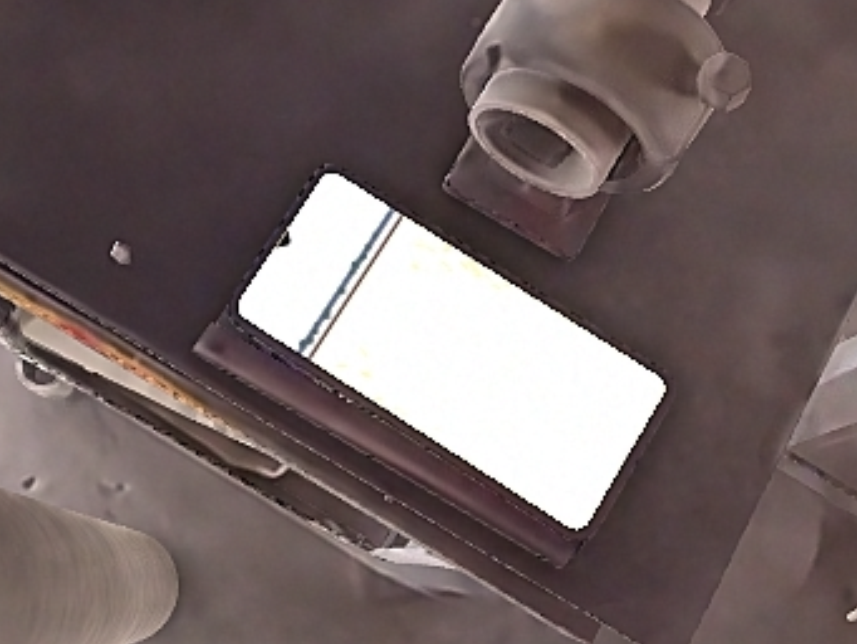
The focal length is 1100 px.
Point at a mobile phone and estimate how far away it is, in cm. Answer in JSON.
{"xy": [363, 330], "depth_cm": 42.3}
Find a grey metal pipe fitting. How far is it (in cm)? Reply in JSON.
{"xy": [654, 91], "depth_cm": 32.7}
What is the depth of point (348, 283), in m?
0.426
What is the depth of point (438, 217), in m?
0.443
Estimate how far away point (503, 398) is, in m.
0.420
